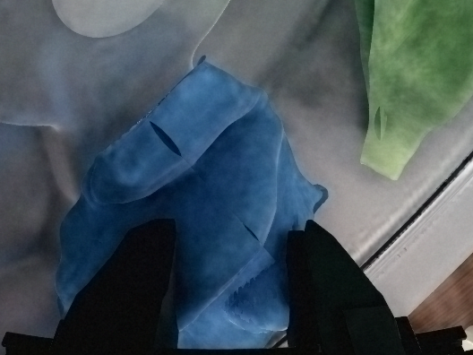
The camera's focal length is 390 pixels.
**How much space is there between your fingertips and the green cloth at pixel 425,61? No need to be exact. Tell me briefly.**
About 7 cm straight-line.

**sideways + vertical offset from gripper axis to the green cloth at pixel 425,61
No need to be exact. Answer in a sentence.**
Move the gripper 6 cm right and 5 cm up.

